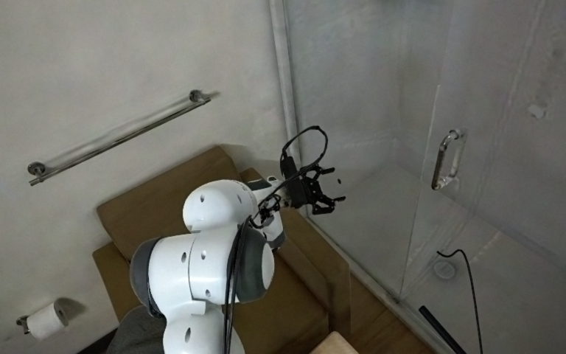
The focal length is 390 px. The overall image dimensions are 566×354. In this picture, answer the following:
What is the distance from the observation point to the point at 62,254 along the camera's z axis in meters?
1.575

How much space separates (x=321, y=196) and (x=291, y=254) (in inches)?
22.77

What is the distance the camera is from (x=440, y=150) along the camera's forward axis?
3.808ft

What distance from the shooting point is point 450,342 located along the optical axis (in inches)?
33.65

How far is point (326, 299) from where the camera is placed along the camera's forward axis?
58.86 inches

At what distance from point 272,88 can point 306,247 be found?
29.36 inches

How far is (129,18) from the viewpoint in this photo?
1266 mm

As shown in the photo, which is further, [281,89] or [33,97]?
[281,89]

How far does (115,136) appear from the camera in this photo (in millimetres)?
1446

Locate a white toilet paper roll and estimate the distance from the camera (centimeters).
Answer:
[49, 323], 157.5 centimeters

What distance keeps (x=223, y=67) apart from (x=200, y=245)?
114.2 centimetres

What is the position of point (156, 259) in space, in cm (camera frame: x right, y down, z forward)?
(-18.4, 12.0, 56.9)

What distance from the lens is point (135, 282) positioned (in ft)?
1.872

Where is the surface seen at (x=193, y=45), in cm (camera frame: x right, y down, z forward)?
(-33.1, -48.7, 144.3)

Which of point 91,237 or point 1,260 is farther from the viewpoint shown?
point 91,237

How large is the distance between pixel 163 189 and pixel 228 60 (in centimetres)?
57.7

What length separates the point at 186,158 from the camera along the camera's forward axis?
1.695m

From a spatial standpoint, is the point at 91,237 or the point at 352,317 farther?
the point at 352,317
